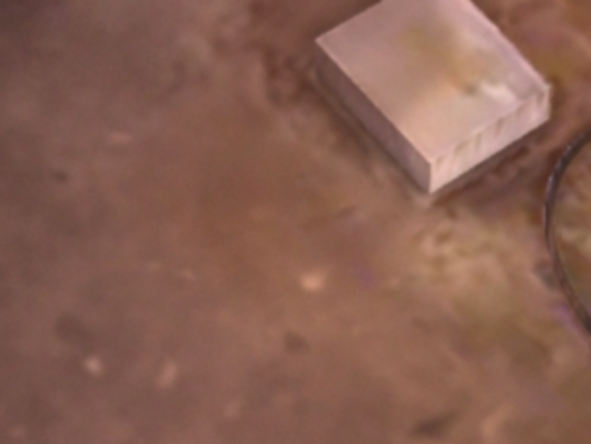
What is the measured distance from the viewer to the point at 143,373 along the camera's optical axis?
4.834 feet

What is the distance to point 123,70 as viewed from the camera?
1557mm

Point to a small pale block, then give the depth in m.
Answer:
(435, 78), 1.516 m

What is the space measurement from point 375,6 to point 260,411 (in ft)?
0.70

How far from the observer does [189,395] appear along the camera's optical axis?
4.814 feet

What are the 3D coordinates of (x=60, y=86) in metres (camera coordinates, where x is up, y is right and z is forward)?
(0.067, -0.115, 1.553)

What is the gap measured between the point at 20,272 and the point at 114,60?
0.413 ft

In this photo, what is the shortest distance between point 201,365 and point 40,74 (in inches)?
7.13

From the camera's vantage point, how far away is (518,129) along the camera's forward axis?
5.005ft

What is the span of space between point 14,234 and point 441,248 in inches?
8.01

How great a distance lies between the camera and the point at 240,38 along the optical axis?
1.56 meters

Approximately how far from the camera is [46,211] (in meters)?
1.52

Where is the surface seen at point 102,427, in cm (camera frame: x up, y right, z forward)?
(-9.5, -8.9, 146.0)

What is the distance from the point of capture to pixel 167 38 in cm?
156.6

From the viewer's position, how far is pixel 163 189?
1.52 metres
